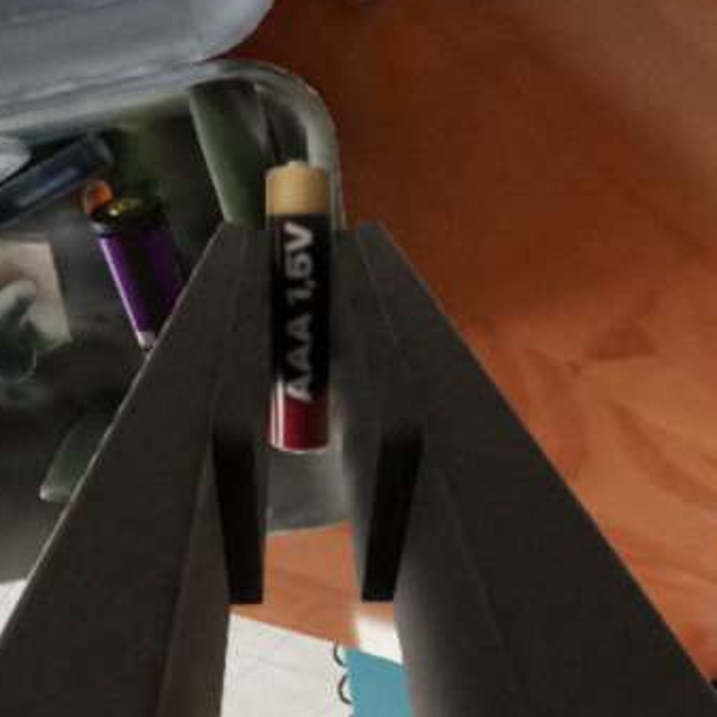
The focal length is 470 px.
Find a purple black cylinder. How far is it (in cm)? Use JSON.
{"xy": [143, 226], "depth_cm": 13.5}
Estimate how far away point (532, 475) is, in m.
0.029
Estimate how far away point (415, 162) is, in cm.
16.1
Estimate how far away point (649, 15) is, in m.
0.144
